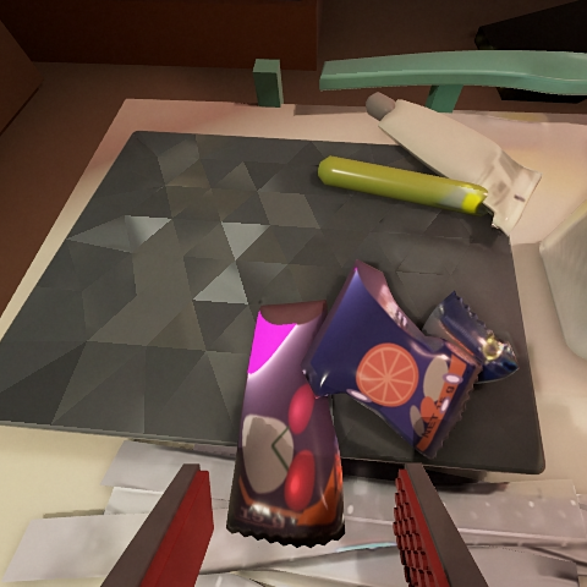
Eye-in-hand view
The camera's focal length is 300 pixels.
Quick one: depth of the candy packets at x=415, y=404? It's 119 mm away.
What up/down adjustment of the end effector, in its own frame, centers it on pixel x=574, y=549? Go 69 mm down.
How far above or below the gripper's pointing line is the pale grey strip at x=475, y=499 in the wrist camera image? I'd say 52 mm down.
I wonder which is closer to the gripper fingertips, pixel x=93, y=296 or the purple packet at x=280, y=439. The purple packet at x=280, y=439 sits closer.
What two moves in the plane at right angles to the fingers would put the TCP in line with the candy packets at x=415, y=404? Move 44 mm right and 9 mm up.
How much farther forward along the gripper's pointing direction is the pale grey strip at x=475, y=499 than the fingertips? Roughly 47 mm ahead of the tips.
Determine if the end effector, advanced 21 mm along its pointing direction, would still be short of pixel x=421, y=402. yes
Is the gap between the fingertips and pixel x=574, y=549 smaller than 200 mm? yes
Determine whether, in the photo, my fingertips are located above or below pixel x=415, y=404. The fingertips appear below pixel x=415, y=404 in the photo.
